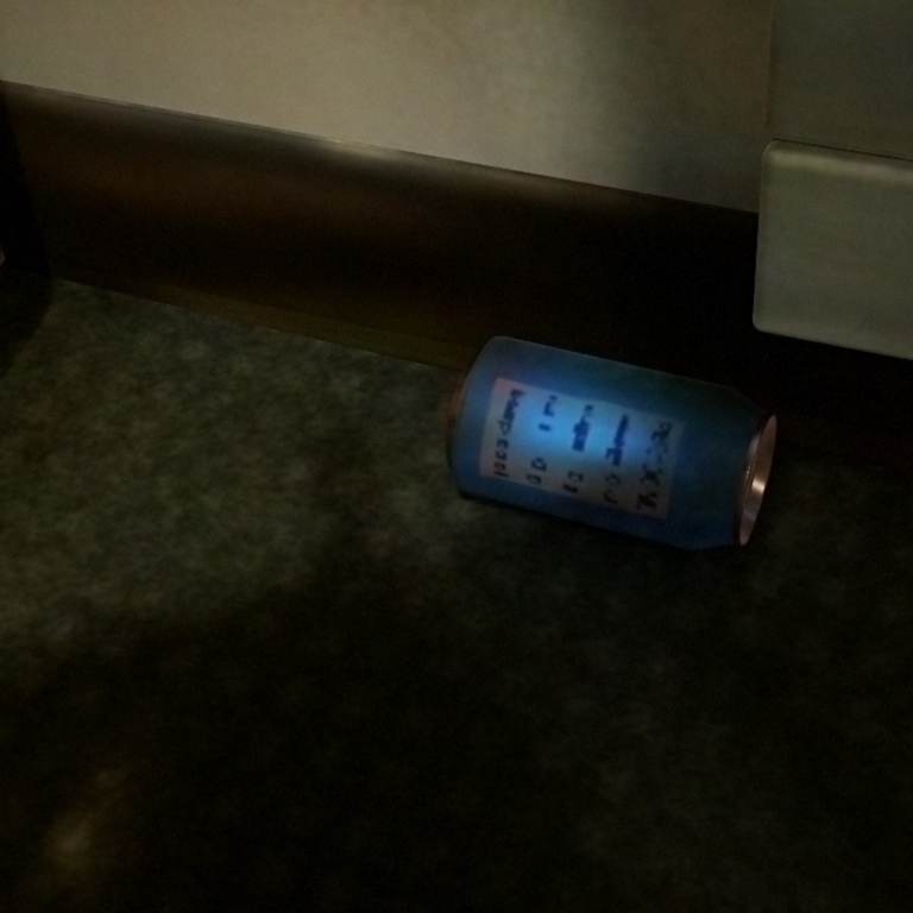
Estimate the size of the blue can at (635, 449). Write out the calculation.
True span ≈ 13.3 cm
Edges: (451, 404), (766, 482)
Span in pixels = sqrt((766 - 451)^2 + (482 - 404)^2) = 325 px
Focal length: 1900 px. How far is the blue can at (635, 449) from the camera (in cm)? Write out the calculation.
Distance from the camera = focal length * true span / span in pixels = 1900 * 13.3 / 325 = 77.8 cm
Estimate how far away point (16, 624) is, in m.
0.75
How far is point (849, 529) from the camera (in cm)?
76.6
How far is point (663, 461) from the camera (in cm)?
71.9
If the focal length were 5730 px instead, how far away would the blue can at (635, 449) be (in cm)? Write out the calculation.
Distance from the camera = focal length * true span / span in pixels = 5730 * 13.3 / 325 = 234.5 cm
